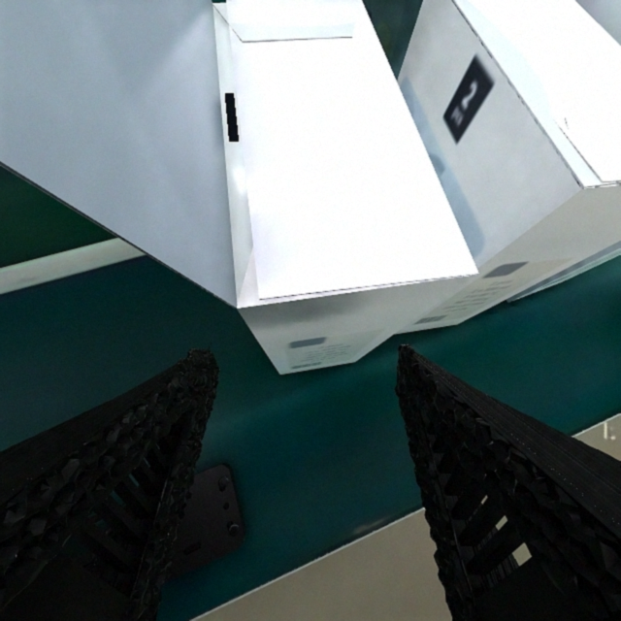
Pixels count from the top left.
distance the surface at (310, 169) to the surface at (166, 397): 97 mm
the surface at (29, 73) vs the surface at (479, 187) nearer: the surface at (29, 73)
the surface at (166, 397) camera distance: 68 mm
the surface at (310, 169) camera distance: 106 mm
